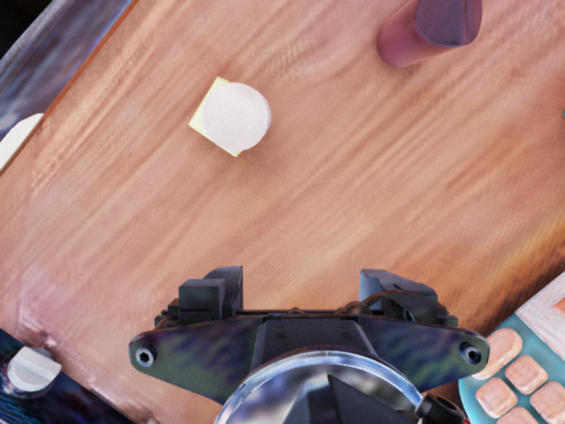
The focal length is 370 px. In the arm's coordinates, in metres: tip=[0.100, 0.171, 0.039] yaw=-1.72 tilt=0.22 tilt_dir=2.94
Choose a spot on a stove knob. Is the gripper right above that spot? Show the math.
Stove knob: pixel (24, 368)
Going straight down, the gripper lands at: (295, 238)
Error right in the picture ≈ -0.176 m
Error up in the picture ≈ -0.080 m
Picture right, in the arm's axes = (cos(yaw), sin(yaw)) = (cos(-1.72), sin(-1.72)) = (-0.149, -0.989)
Picture up, in the arm's axes = (-sin(yaw), cos(yaw)) = (0.989, -0.149)
Move = error right × picture right + error up × picture up = -0.176 × (-0.149, -0.989) + (-0.080) × (0.989, -0.149) = (-0.053, 0.186) m
New position = tip + move = (0.100, 0.171) + (-0.053, 0.186) = (0.047, 0.357) m
Distance to move = √((-0.053)² + 0.186²) = 0.193 m
Lined up (within 0.02 m)? 0.193 ≥ 0.02, so no
